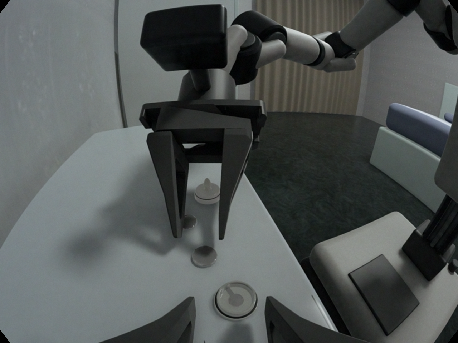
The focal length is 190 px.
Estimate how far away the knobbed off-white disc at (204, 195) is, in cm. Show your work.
Physical size ≈ 2.9 cm
Endpoints: (198, 202), (216, 184)
Size in the image = sqrt((216 - 198)^2 + (202 - 184)^2) = 25 px
Distance = focal length * physical size / size in the image = 190 * 2.9 / 25 = 22.0 cm
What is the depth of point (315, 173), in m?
1.159
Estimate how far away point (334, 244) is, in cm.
44.7
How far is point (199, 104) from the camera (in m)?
0.136
